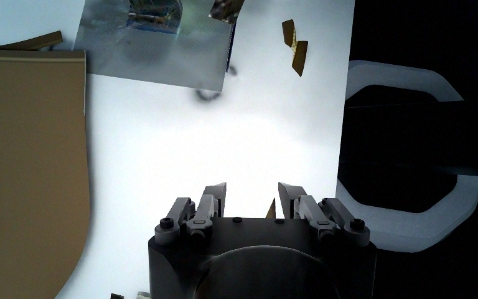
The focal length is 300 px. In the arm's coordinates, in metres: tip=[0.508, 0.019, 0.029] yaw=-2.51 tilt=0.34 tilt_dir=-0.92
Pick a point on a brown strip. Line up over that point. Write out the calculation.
Brown strip: at (302, 51)
Spot straight below the gripper: (250, 188)
Gap right in the image ~ 0.057 m
Gap up in the image ~ 0.151 m
Image right, in the arm's axes = (cos(yaw), sin(yaw)) = (cos(-2.51), sin(-2.51)) = (-0.807, -0.590)
Image up, in the arm's axes = (-sin(yaw), cos(yaw)) = (0.590, -0.807)
Move = gap right * image right + gap up * image up = 0.057 * (-0.807, -0.590) + 0.151 * (0.590, -0.807) = (0.043, -0.155) m
Target = tip + move = (0.508, 0.019) + (0.043, -0.155) = (0.551, -0.136) m
Distance to move = sqrt(0.043**2 + (-0.155)**2) = 0.161 m
Lined up already (within 0.02 m)? 0.161 >= 0.02, so no
